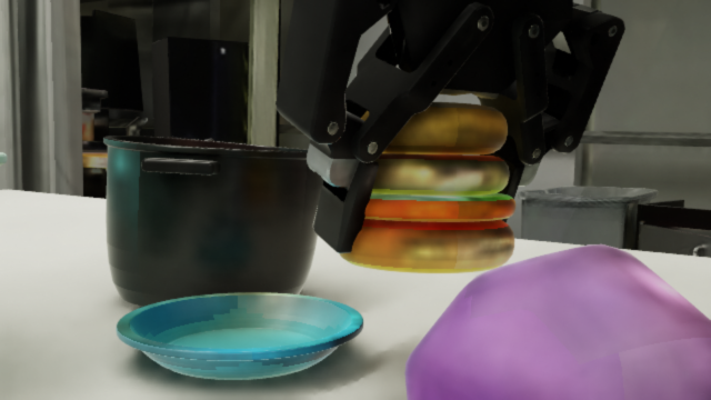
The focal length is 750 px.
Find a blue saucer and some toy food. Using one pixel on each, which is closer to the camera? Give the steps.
Blue saucer: pixel (207, 342), depth ≈ 30.5 cm
Toy food: pixel (423, 178), depth ≈ 26.8 cm
Compare the depths: 26.8 < 30.5
Closer: toy food
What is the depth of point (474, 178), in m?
0.272
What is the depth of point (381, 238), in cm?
27.1
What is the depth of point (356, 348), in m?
0.316
